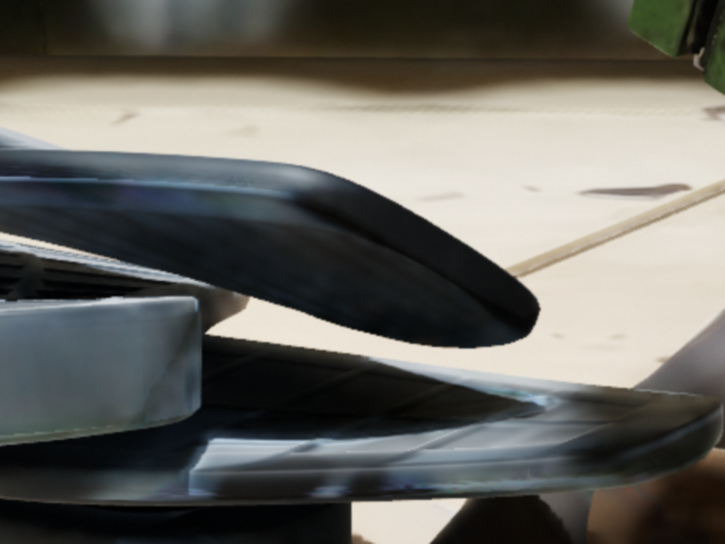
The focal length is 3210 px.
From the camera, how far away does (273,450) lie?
41.1 centimetres

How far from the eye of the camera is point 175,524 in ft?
1.38

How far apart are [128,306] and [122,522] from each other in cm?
5.2

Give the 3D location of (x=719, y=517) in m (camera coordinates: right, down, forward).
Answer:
(0.051, 0.035, 0.455)

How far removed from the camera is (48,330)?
0.37m

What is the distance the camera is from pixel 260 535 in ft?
1.37

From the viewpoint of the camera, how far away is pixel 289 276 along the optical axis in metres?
0.42

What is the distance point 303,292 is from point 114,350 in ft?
0.19

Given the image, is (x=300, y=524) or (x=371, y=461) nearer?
(x=371, y=461)

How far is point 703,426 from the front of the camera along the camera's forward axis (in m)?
0.41

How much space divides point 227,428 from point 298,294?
2.0 centimetres

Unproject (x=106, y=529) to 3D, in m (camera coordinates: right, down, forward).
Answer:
(-0.033, 0.034, 0.420)

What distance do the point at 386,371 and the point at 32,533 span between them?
0.07m

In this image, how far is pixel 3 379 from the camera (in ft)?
1.21

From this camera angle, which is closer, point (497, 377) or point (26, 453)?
point (26, 453)

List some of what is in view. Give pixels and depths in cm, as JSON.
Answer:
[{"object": "shoe sole", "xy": [279, 259], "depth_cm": 41.4}]

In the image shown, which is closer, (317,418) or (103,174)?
(103,174)

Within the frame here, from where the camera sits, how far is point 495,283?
1.340 ft
